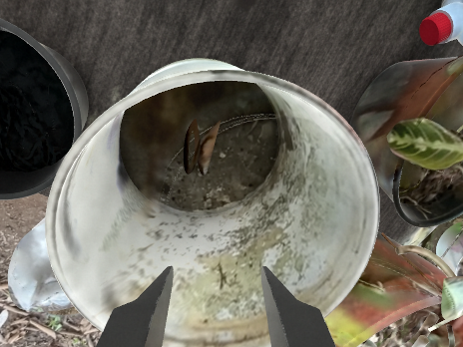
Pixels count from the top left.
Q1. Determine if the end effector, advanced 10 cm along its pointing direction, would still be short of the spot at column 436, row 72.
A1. Yes.

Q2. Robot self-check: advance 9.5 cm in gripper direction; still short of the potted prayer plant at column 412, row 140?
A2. Yes.

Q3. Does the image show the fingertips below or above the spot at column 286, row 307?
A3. Above.

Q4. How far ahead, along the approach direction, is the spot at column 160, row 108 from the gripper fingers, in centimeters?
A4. About 22 cm.

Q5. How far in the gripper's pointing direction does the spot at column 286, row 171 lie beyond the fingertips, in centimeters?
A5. About 20 cm.

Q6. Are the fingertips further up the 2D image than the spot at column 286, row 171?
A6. No.

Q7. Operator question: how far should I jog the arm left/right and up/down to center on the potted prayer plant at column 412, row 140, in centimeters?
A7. Right by 17 cm, up by 2 cm.

